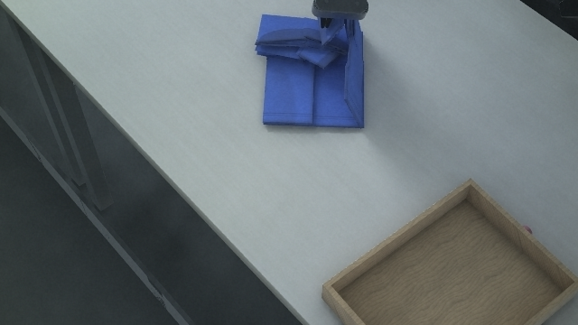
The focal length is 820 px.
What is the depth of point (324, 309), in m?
1.127
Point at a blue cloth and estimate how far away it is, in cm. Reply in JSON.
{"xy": [306, 85], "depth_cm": 133.7}
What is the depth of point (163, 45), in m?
1.399
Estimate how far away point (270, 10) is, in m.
1.445
